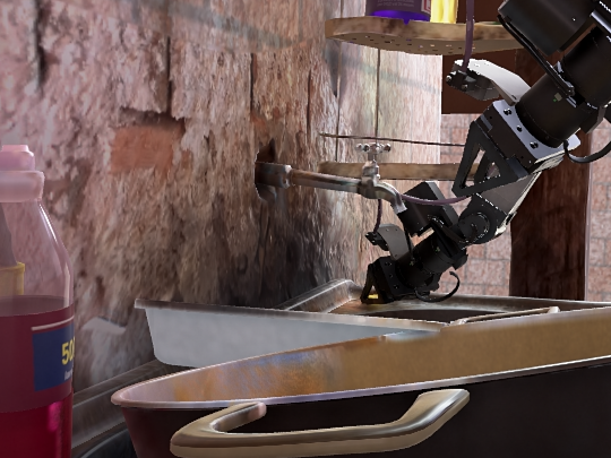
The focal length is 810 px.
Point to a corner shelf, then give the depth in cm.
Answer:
(377, 32), 124.4 cm

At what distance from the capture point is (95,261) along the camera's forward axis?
774 millimetres

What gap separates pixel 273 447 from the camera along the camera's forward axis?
9.60 inches

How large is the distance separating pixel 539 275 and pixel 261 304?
1.574 feet

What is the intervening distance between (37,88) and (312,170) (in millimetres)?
643

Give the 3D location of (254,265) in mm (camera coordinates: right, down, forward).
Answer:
(-70, 49, 1103)

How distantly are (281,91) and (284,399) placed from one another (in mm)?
884

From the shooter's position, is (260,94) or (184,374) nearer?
(184,374)

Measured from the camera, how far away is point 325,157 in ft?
4.402

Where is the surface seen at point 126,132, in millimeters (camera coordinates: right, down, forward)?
(-177, -95, 811)

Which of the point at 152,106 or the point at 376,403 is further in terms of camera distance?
the point at 152,106

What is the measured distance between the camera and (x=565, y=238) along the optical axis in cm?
129.2

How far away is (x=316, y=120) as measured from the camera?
4.253 feet

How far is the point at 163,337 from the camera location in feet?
2.562

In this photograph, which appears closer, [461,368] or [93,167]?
[461,368]

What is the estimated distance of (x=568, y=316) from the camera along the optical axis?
64.4cm

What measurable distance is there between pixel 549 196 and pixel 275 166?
471 mm

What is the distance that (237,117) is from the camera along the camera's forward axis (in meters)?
1.034

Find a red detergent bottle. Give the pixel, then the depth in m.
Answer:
(13, 321), 0.434 m
